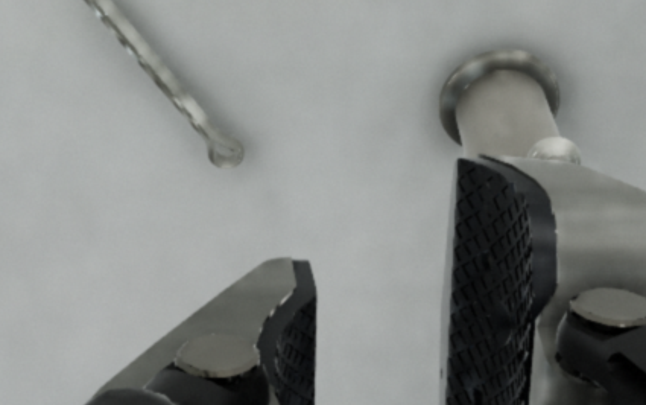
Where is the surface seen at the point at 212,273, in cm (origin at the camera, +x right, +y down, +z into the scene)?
(-2.8, 1.8, 25.3)

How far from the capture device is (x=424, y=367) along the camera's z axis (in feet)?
0.910

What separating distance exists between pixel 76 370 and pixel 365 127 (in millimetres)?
112

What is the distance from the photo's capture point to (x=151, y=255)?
24.9 centimetres

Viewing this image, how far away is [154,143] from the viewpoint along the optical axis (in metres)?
0.227

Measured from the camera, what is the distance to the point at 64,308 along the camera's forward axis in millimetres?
260

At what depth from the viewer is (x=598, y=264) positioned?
101 millimetres

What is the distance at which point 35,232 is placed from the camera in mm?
243

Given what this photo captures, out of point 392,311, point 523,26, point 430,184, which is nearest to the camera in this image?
point 523,26

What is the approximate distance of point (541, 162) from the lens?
0.116 meters

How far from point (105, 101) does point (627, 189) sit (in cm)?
14.0

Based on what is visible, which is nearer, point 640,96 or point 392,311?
point 640,96

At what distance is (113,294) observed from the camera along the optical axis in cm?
25.7

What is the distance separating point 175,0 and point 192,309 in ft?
0.297

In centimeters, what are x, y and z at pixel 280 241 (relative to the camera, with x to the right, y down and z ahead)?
(-1.1, 1.0, 24.7)

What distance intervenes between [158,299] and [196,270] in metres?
0.015

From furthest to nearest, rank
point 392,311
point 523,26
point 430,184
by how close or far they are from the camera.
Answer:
point 392,311, point 430,184, point 523,26

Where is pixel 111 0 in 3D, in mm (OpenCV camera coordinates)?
(-44, -42, 204)

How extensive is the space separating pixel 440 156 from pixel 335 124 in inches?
1.04

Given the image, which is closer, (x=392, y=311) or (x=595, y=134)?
(x=595, y=134)

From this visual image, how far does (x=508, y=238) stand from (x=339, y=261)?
0.141 meters

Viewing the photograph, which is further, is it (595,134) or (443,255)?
(443,255)

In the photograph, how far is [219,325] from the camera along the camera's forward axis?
11.7 cm
